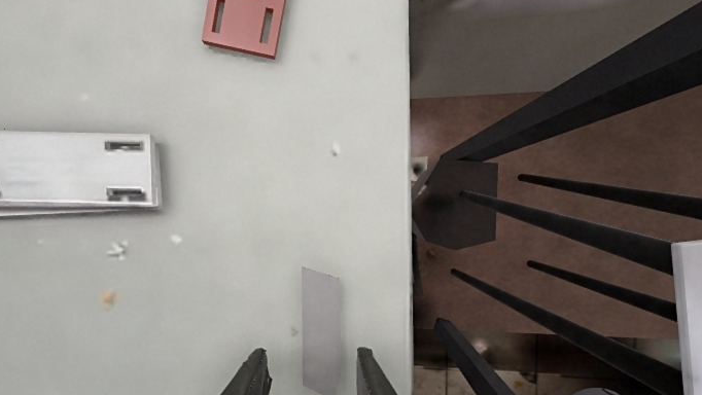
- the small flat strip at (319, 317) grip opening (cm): 1.6
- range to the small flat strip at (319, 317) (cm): 9.9
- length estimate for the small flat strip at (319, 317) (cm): 5.2
